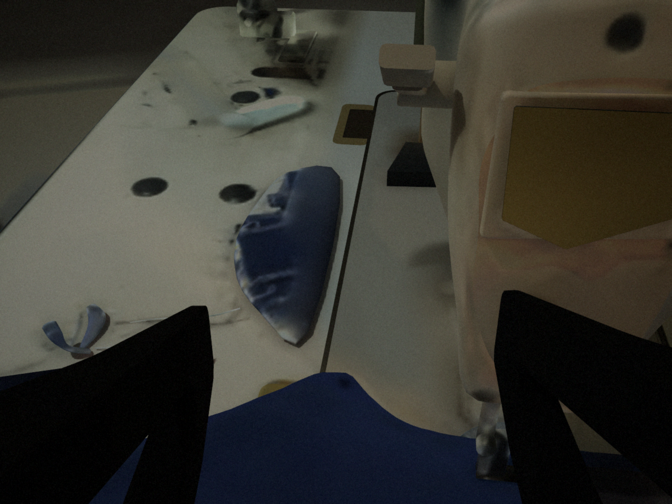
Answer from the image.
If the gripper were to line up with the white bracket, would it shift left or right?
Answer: Right, as far as I can tell.
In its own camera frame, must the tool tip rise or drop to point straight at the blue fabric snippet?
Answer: Down from the camera's view.
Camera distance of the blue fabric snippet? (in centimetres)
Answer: 35 cm or so.
